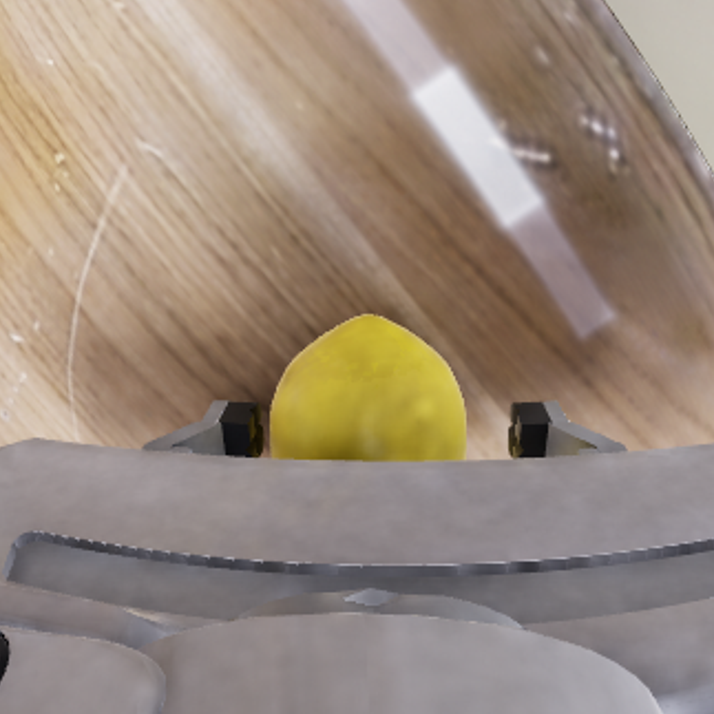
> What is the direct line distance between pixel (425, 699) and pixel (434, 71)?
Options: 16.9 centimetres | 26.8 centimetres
16.9 centimetres
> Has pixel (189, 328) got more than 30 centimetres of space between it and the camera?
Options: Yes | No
No
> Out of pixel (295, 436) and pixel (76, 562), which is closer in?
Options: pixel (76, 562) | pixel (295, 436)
pixel (76, 562)
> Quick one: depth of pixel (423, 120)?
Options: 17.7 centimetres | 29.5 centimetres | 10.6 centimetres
17.7 centimetres
